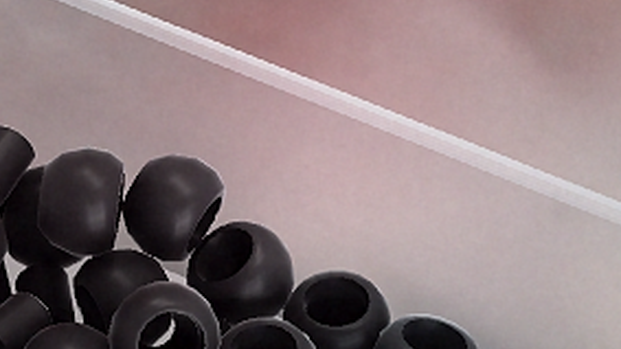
the spot at column 12, row 299 distance from viewpoint: 69 centimetres
sensor-to-spot at column 106, row 251 distance: 69 centimetres
the spot at column 64, row 154 range from camera: 69 centimetres
